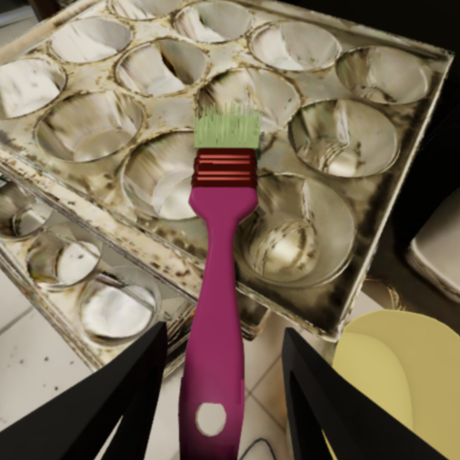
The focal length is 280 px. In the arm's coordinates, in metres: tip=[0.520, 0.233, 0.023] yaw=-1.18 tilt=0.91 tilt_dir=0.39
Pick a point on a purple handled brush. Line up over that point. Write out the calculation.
Purple handled brush: at (228, 195)
Spot straight below the gripper: (225, 338)
Error right in the picture ≈ -0.002 m
Error up in the picture ≈ 0.074 m
Picture right, in the arm's axes = (cos(yaw), sin(yaw)) = (cos(-1.18), sin(-1.18)) = (0.381, -0.925)
Picture up, in the arm's axes = (-sin(yaw), cos(yaw)) = (0.925, 0.381)
Move = error right · picture right + error up · picture up = -0.002 · (0.381, -0.925) + 0.074 · (0.925, 0.381) = (0.068, 0.030) m
Target = tip + move = (0.520, 0.233) + (0.068, 0.030) = (0.588, 0.263) m
Length of the move = √(0.068² + 0.030²) = 0.074 m
Lined up already (within 0.02 m)? 0.074 ≥ 0.02, so no
